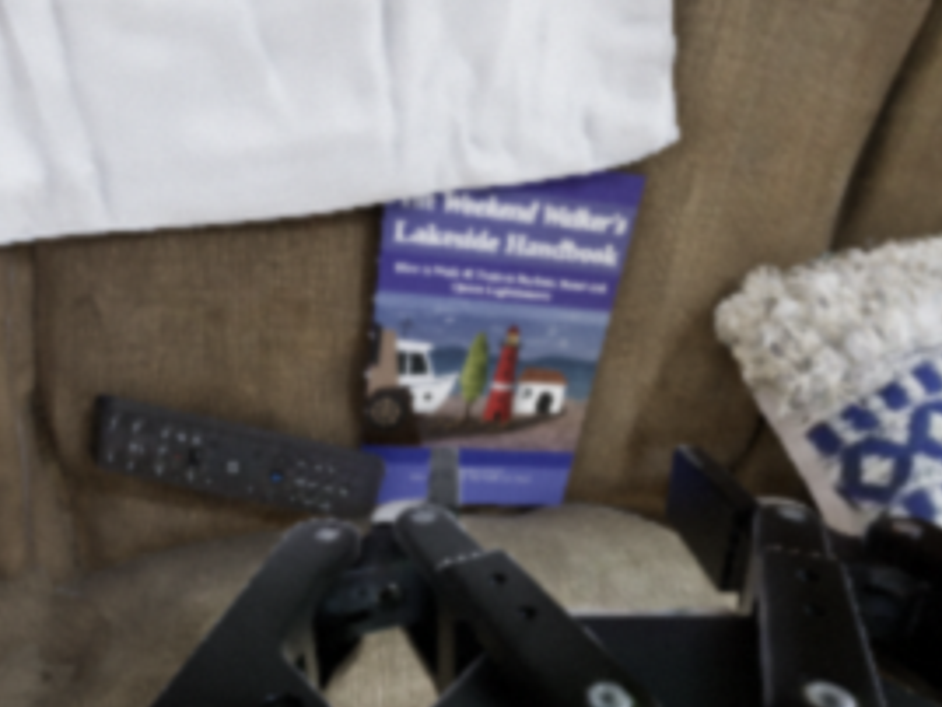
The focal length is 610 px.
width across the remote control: 49 millimeters
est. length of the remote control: 176 millimeters
